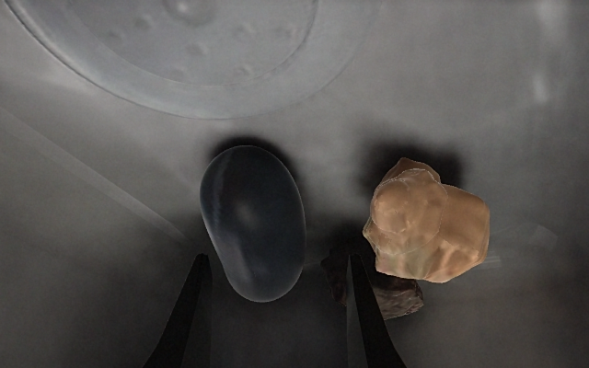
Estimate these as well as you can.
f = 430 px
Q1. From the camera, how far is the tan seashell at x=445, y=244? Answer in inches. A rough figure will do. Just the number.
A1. 4

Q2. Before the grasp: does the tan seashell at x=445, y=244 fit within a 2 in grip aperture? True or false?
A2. true

